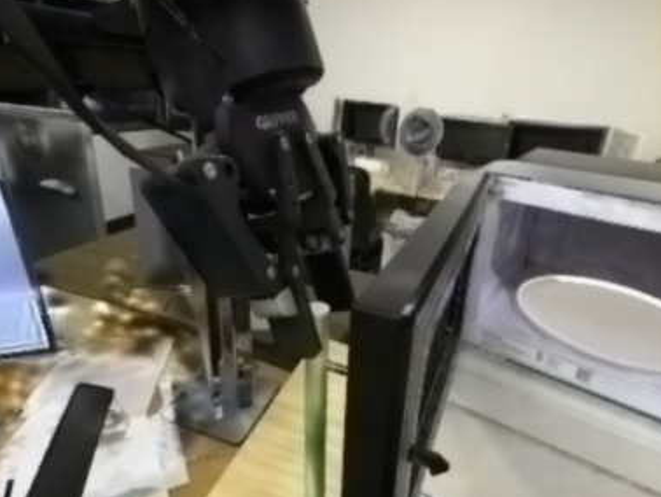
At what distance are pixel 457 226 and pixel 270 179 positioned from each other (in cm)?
16.8

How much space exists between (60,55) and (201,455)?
2.675 ft

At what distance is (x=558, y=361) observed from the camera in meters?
0.50

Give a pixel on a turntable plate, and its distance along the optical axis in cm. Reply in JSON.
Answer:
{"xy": [625, 338], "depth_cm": 52.9}

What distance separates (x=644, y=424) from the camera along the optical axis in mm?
458

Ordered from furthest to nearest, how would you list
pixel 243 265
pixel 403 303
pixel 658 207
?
pixel 658 207
pixel 403 303
pixel 243 265

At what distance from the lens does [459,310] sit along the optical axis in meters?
0.50

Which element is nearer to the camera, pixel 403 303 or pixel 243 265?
pixel 243 265

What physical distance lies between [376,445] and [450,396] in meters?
0.36

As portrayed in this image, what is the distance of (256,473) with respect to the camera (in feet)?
2.44

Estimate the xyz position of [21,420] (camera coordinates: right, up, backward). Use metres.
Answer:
(-0.636, -0.359, -0.904)

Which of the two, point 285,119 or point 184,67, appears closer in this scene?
point 184,67

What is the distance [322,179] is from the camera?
0.22 metres

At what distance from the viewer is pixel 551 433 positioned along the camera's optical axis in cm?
48.2

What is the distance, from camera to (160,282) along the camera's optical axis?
1252mm

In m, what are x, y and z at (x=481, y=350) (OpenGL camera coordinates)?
(0.215, -0.143, -0.573)

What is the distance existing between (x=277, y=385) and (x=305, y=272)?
0.36 metres

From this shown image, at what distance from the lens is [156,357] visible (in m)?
1.11
